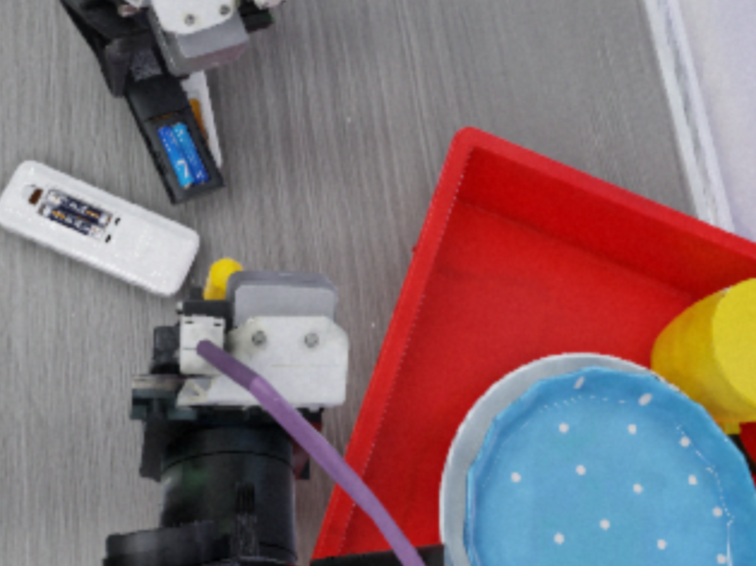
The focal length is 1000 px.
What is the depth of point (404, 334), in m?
0.61
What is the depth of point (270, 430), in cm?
42.2
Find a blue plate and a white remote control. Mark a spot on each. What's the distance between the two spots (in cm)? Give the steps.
Blue plate: at (586, 468), depth ≈ 63.8 cm
White remote control: at (152, 245), depth ≈ 66.5 cm
Offset in the image plane ≈ 31.4 cm
Depth offset = 66.5 - 63.8 = 2.7 cm
Distance = √(offset in the image plane² + depth offset²) = √(31.4² + 2.7²) = 31.5 cm
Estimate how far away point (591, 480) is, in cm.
63.6
